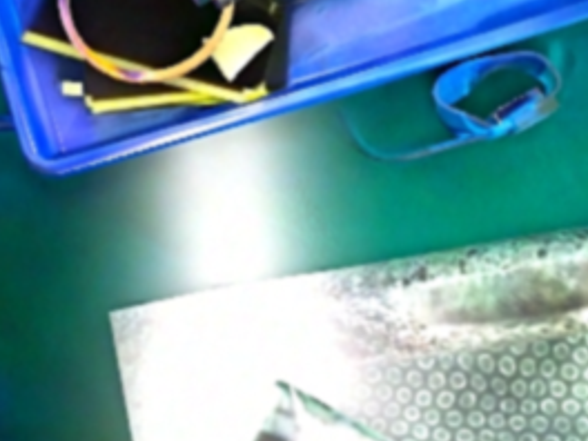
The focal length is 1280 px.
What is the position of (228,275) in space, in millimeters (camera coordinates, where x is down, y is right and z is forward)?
(27, -33, 637)

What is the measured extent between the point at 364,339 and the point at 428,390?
39 mm

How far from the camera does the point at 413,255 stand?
645 millimetres

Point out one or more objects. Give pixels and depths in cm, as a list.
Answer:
- cream-yellow ring (203, 52): 61.5 cm
- silvery dotted sheet (526, 417): 63.7 cm

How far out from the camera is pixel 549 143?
65.7 cm

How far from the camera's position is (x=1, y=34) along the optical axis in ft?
1.954

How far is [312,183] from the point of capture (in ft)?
2.119

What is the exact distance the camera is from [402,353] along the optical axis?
0.636 m

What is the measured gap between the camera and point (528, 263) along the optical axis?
64.6 cm

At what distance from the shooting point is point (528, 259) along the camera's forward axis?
2.119 ft

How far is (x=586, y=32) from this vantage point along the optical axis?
66.5 centimetres

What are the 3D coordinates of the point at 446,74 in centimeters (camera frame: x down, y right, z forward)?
(-7.0, 7.2, 62.6)
